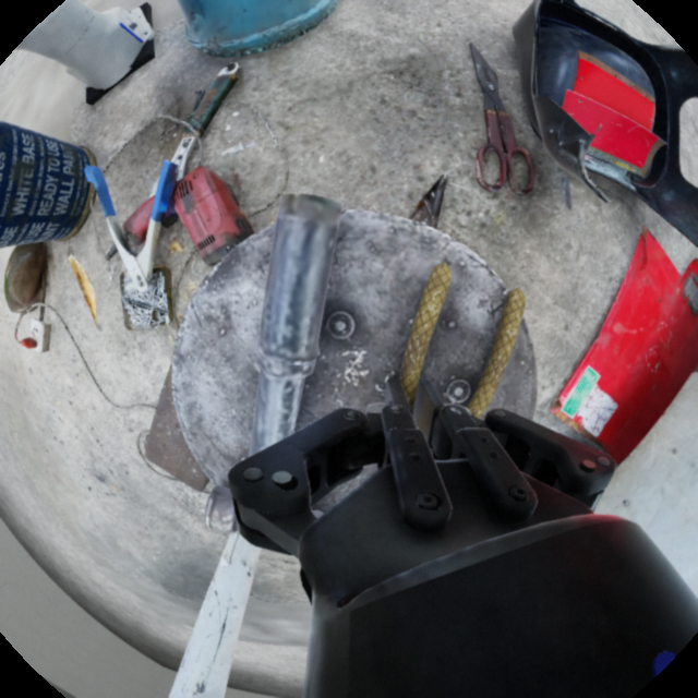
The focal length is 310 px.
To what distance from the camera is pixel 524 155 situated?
339mm

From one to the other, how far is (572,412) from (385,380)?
18.75 inches

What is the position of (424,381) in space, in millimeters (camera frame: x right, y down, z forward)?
(40, 17, 158)

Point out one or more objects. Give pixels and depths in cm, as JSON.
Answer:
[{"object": "yellow brown scrap", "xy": [92, 302], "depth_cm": 44.4}, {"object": "silver hammer", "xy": [285, 366], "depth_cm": 13.7}, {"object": "white pole", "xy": [225, 617], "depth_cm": 21.9}, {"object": "yellow handled pliers", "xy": [428, 311], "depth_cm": 14.1}]

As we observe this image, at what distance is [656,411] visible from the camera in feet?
1.46

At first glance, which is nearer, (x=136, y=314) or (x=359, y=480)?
(x=359, y=480)

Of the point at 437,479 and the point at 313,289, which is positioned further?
the point at 313,289

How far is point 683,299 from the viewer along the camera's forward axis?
0.37 metres

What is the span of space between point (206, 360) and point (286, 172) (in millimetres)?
323

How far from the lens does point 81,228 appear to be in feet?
1.32

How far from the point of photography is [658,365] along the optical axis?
41.6 cm

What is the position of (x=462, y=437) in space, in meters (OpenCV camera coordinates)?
(0.038, 0.029, 0.095)

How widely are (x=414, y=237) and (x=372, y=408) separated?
88mm

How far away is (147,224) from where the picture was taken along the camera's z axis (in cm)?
36.0

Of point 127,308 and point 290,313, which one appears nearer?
point 290,313

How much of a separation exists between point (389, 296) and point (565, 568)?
5.68 inches

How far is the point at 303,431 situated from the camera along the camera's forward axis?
101mm

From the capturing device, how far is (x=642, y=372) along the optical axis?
0.42m
